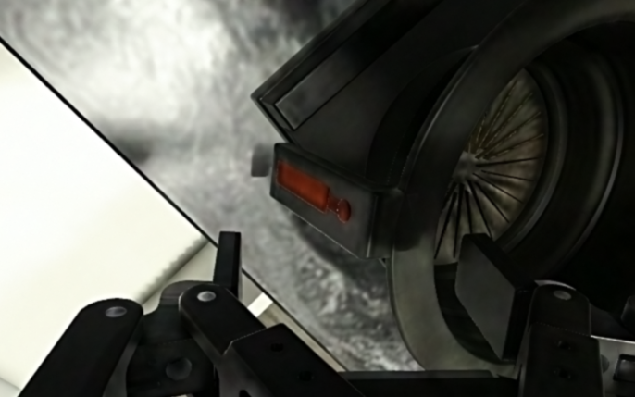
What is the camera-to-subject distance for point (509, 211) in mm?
318

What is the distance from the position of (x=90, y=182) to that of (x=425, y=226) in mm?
305

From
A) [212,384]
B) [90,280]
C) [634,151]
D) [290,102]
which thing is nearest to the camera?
[212,384]

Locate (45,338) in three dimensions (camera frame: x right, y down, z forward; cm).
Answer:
(-22.9, 11.8, 42.7)

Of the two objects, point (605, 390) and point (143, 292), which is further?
point (143, 292)

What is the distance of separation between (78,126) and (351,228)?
0.285 m

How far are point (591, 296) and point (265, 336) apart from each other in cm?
24.3

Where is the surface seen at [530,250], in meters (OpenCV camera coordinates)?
(0.123, 0.030, 0.310)

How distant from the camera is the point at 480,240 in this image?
15.9cm

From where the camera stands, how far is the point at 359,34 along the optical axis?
232 millimetres

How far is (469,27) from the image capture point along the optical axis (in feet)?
0.900

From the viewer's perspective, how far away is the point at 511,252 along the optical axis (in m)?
0.315

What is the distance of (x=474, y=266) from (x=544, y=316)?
0.042 m

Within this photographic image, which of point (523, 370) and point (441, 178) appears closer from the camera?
point (523, 370)

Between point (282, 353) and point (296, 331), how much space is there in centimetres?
131.0

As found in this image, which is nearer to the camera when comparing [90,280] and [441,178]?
[441,178]

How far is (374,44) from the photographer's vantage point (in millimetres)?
237

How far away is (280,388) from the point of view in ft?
0.266

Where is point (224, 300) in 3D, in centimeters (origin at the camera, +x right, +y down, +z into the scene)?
(-2.0, 2.2, 11.3)

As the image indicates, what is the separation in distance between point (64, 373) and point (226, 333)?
0.097 feet

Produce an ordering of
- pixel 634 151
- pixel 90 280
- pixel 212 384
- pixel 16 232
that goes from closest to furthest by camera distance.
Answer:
pixel 212 384 → pixel 634 151 → pixel 16 232 → pixel 90 280

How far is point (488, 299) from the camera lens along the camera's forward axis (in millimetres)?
147

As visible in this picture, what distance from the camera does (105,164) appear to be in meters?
0.405
